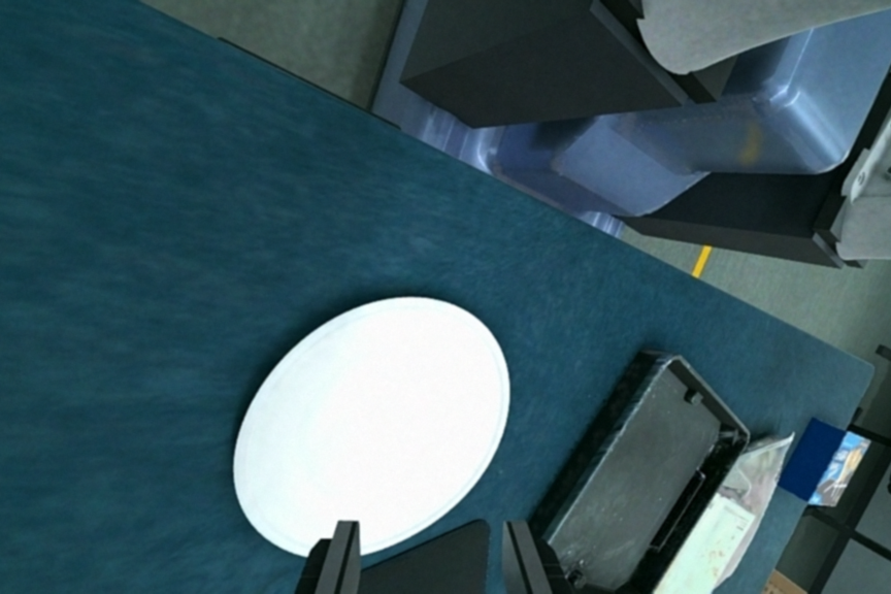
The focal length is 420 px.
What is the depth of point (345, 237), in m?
0.263
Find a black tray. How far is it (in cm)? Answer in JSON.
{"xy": [655, 503], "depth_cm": 55.8}
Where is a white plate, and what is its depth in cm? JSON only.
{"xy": [418, 405], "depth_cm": 32.6}
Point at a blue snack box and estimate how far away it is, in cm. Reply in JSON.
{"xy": [811, 476], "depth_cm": 73.3}
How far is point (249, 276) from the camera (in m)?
0.243
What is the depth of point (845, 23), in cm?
39.9
